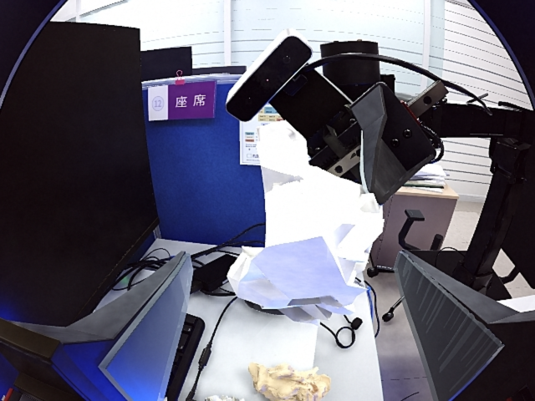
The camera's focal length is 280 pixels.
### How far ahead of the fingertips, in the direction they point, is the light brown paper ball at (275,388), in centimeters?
7.6

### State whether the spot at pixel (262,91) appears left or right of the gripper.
left

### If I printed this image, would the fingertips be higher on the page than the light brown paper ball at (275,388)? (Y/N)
Y.

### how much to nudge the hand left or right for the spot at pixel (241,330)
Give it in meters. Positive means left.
0.059

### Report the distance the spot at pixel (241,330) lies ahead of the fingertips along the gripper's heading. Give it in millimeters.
212

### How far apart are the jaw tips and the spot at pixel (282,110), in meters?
0.137

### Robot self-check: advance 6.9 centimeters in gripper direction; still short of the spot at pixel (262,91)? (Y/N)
Y.

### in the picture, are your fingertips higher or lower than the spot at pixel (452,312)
Higher.

